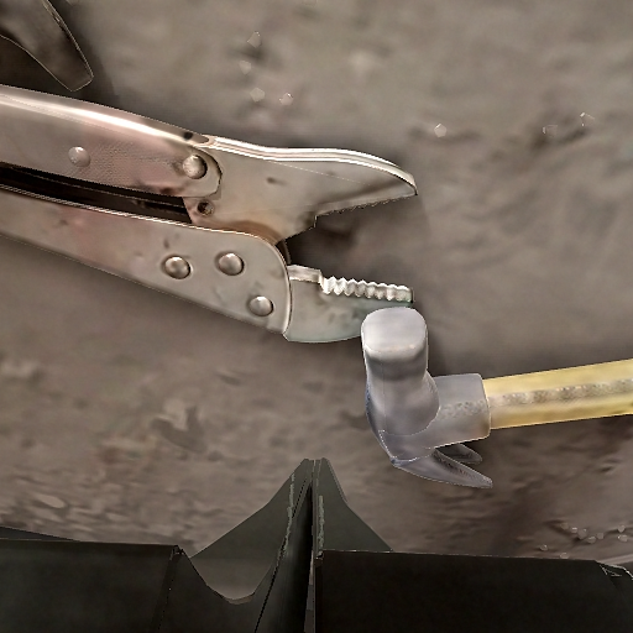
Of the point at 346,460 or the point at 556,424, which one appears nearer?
the point at 556,424

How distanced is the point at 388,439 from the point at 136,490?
0.147m

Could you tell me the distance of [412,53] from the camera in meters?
0.159

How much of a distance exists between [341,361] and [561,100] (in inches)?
4.69

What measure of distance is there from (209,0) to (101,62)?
35 mm

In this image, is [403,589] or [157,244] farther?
[157,244]

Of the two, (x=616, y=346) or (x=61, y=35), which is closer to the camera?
(x=61, y=35)

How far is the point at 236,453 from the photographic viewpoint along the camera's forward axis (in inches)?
10.72

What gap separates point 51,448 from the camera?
275 millimetres

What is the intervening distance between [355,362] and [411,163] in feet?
0.280

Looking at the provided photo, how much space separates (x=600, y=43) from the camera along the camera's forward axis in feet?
0.511

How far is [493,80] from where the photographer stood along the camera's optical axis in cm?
16.3

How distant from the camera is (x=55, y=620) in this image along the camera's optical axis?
3.3cm

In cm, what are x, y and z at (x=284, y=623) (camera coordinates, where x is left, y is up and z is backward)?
(0.5, -4.8, -9.1)

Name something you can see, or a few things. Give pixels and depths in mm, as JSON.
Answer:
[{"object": "silver locking pliers", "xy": [226, 277], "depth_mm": 188}]

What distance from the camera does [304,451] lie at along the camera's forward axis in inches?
10.62

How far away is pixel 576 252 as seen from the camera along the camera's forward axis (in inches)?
7.77

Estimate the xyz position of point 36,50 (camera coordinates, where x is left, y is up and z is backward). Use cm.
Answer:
(7.1, 6.8, -15.0)
